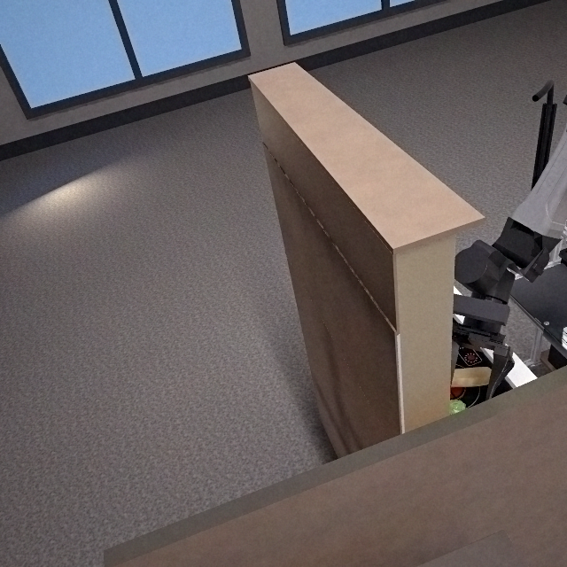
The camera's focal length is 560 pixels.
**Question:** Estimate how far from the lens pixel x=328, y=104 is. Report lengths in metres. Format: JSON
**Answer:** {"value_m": 0.922}

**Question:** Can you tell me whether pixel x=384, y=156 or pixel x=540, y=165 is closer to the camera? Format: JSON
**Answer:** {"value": "pixel x=384, y=156"}

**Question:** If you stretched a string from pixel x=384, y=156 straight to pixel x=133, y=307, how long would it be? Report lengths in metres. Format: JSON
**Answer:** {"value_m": 1.807}

